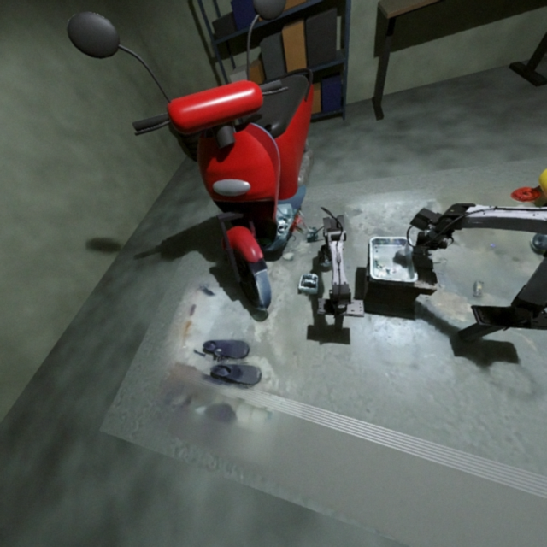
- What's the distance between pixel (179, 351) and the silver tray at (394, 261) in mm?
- 1476 millimeters.
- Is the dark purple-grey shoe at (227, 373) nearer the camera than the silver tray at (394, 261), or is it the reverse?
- The silver tray.
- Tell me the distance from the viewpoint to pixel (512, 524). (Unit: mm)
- 660 millimeters.
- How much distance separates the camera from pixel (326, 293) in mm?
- 1281 millimeters.
